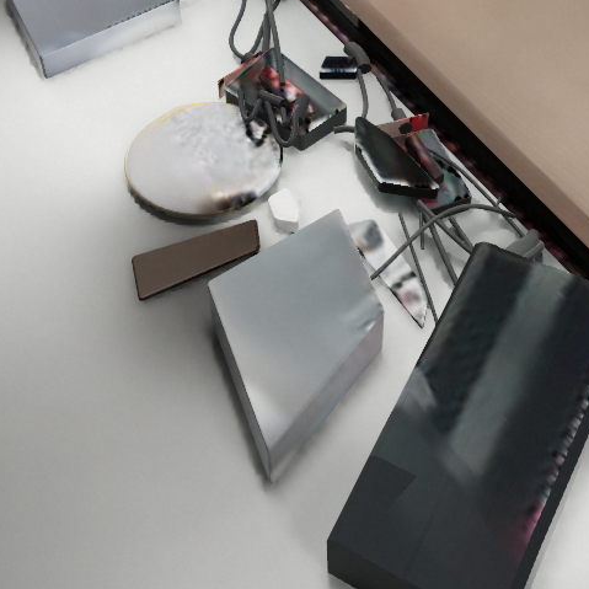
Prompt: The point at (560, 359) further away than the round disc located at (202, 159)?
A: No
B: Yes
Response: A

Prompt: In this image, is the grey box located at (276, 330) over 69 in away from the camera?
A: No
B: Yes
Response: A

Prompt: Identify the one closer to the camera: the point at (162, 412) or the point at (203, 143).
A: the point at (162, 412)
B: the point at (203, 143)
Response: A

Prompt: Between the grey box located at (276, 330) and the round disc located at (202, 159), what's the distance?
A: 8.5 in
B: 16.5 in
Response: A

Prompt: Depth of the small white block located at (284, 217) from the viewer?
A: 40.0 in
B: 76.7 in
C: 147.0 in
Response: A

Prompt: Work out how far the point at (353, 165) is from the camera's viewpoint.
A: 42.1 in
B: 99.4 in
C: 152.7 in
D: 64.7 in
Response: A

